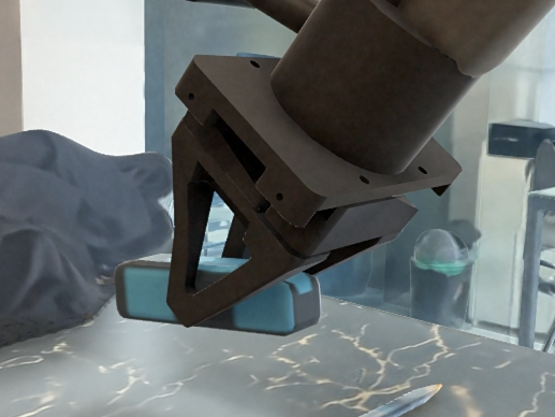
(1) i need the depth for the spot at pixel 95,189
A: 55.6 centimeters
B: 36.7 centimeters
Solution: A
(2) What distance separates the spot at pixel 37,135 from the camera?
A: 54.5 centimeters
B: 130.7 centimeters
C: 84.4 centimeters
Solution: A
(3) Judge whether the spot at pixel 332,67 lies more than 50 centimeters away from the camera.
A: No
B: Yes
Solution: A
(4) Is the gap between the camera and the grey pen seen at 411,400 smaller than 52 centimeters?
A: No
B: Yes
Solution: B
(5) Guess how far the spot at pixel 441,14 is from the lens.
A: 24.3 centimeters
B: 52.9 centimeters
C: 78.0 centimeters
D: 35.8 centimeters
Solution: A
